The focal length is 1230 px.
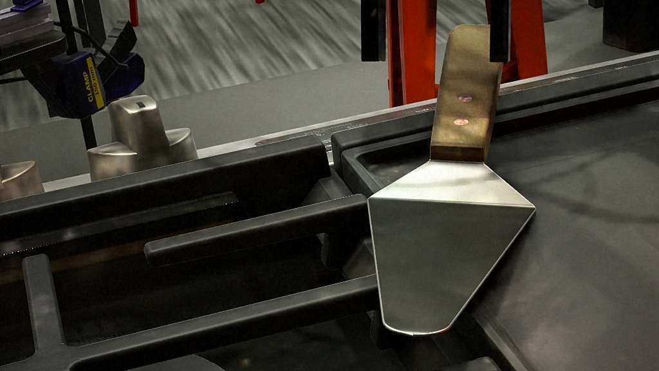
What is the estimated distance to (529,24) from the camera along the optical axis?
2392mm

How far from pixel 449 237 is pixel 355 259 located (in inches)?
2.10

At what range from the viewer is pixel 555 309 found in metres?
0.38

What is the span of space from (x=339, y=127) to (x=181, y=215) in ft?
0.47

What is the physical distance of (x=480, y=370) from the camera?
347 mm

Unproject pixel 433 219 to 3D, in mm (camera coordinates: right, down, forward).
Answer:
(36, 12, 428)

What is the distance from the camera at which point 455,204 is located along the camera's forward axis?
44.5 centimetres

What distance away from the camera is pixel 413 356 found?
395mm

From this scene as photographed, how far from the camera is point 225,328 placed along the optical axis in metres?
0.38

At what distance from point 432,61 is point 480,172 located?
6.454 ft

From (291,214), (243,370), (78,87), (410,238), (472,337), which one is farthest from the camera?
(78,87)

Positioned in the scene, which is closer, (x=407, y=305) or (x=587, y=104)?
(x=407, y=305)

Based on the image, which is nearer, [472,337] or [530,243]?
[472,337]

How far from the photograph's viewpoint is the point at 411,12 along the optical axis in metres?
2.36

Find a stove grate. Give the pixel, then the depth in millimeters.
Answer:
(273,177), 499 millimeters

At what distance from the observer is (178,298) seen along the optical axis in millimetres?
504

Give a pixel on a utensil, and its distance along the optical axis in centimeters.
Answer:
[466, 211], 43.7 centimeters

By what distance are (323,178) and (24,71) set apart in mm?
737

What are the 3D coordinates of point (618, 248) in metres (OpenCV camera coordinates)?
(0.096, 0.021, 0.411)
